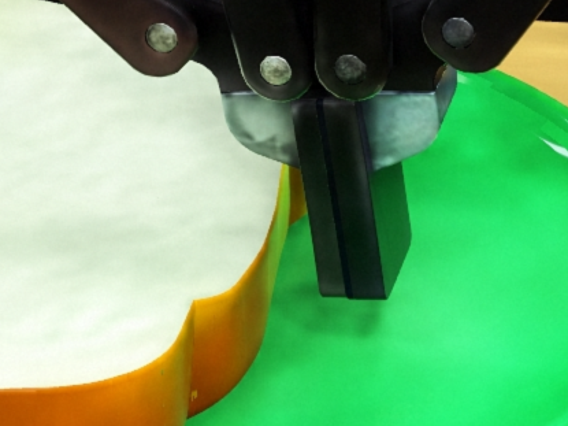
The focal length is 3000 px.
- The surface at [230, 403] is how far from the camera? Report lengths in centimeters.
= 49.0
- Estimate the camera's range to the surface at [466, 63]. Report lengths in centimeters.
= 46.6
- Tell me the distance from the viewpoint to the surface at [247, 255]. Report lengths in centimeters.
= 49.3
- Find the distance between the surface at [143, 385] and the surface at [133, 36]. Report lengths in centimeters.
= 5.7
